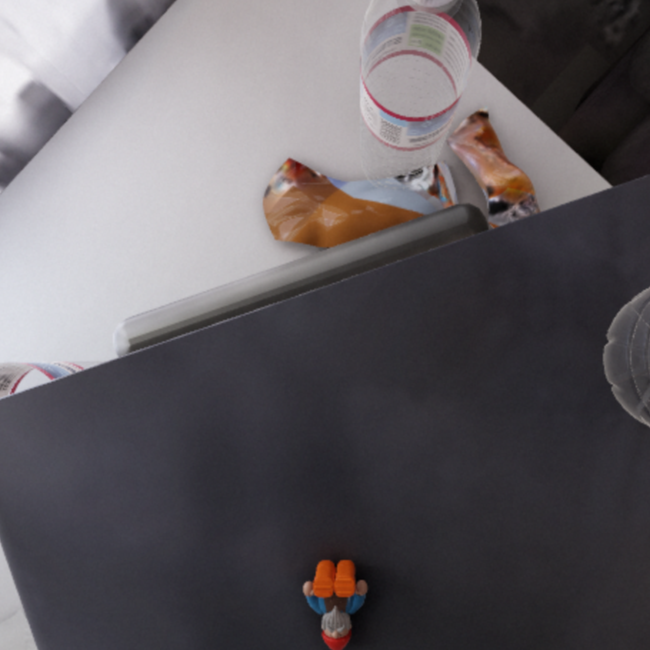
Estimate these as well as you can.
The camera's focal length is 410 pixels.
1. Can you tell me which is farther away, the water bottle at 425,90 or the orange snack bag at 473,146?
The orange snack bag.
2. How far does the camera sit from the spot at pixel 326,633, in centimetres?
15.4 cm.
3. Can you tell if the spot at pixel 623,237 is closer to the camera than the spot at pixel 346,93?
Yes.
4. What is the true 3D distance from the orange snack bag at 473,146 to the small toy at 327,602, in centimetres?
34.7 cm.
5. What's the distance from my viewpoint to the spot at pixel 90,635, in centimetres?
17.1 cm.
